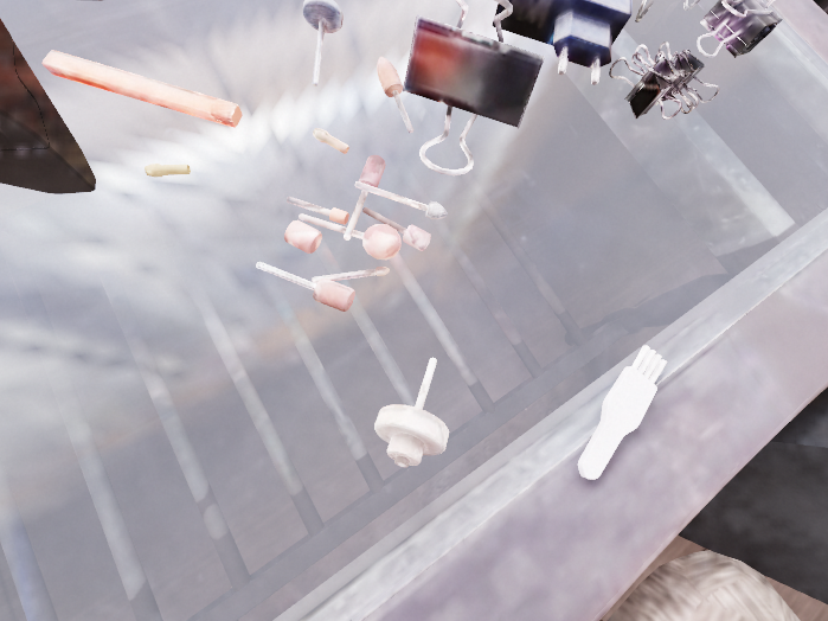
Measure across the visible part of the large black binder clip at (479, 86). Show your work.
Real span ≈ 6.1 cm
Edge pixels: (408, 61), (526, 104)
Apparent span = √((526 − 408)² + (104 − 61)²) = 126 px
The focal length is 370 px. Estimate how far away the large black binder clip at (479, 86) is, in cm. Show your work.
Depth = focal length × real span / apparent span = 370 × 6.1 / 126 = 17.9 cm
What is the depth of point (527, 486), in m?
0.143
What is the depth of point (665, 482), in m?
0.150
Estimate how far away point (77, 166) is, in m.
0.090
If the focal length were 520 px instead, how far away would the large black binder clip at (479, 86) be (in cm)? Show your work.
Depth = focal length × real span / apparent span = 520 × 6.1 / 126 = 25.2 cm
